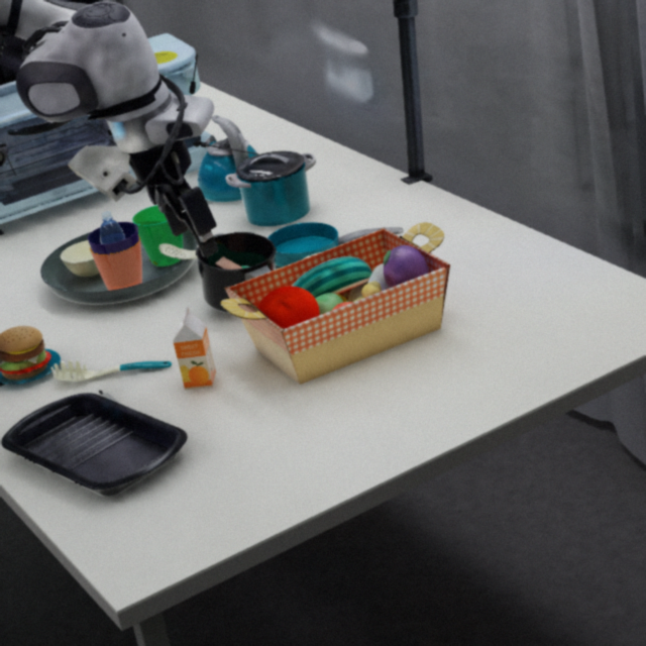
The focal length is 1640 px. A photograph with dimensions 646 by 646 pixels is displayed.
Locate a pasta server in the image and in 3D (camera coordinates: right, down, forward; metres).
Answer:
[66, 374], at (-0.356, 0.072, 2.273)

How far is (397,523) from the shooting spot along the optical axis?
10.611 feet

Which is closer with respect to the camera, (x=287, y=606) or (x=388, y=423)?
(x=388, y=423)

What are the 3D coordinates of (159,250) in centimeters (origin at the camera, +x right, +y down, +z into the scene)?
(-24.8, -11.0, 249.5)

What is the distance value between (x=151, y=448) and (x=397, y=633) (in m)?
0.991

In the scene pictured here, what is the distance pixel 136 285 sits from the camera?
2456 mm

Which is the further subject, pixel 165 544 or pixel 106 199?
pixel 106 199

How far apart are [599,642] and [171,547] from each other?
117.0cm

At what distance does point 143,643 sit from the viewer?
6.236ft

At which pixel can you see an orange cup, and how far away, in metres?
(112, 274), 2.468 metres

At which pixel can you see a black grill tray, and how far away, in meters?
(71,440), 2.137 meters

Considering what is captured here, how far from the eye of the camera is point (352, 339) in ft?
7.165

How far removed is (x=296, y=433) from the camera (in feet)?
6.801

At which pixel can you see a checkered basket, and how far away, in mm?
(377, 317), 2184 mm

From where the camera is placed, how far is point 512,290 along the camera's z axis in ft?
7.635

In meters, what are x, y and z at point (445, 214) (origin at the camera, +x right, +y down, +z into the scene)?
(0.194, -0.172, 2.594)

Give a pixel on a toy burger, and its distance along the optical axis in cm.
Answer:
(24, 362), 230.0 cm

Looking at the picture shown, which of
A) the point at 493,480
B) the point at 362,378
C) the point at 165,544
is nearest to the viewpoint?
the point at 165,544

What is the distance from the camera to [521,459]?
3365 mm

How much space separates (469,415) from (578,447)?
4.517 feet

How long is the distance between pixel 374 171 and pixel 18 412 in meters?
0.845

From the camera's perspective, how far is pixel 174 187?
208.4cm
